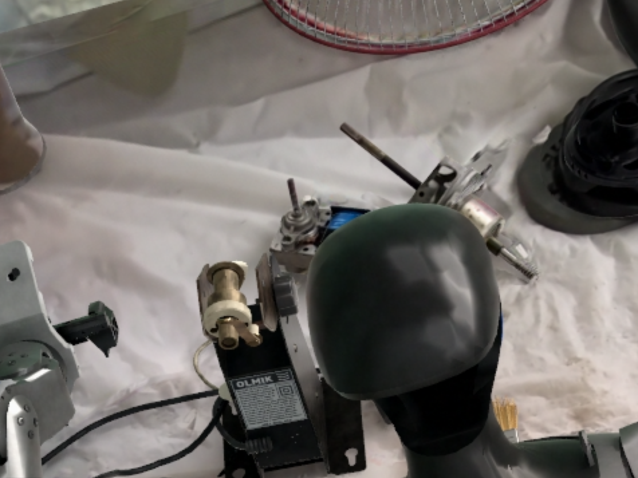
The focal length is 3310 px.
> Estimate the distance from the camera to the black plastic motor cover seen at (601,135).
2.71 metres.
> I want to know how far the metal fan component seen at (455,181) is from the wire fan guard seen at (286,23).
0.33 metres.
> the depth at the black rectangular box seen at (271,338)?
2.52 metres.
> How far from the camera would you say the spot at pixel (599,145) is?
2.70 metres.
> Camera-to-spot at pixel (280,451) range?
2.56 metres.
> How far is the black plastic motor cover seen at (601,135) located from the black rectangular box seen at (271,338)?
0.37 metres.
> Camera distance of the wire fan guard seen at (286,23)?
2.93 metres.
